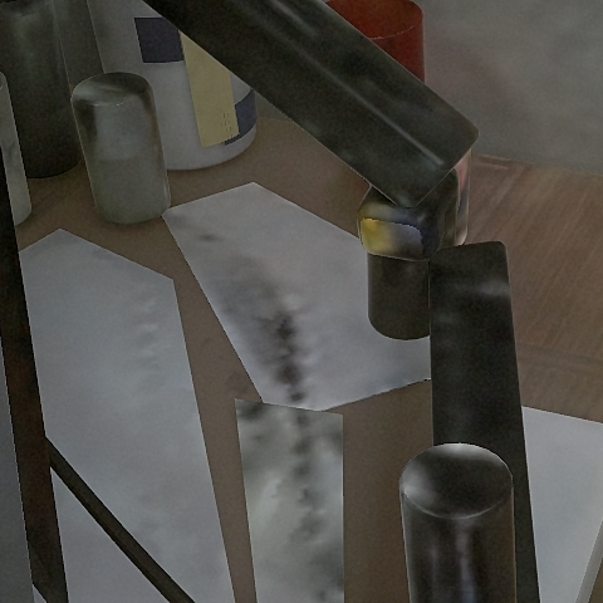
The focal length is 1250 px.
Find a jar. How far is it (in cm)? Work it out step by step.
Position in the image: (121, 163)
Endpoints: (106, 73), (140, 223)
Apparent span = √((140 − 106)² + (223 − 73)²) = 154 px
Physical span ≈ 10.8 cm
Depth = focal length × physical span / apparent span = 1250 × 10.8 / 154 = 87.7 cm
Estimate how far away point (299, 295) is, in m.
0.825
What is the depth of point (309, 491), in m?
0.677
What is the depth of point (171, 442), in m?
0.712
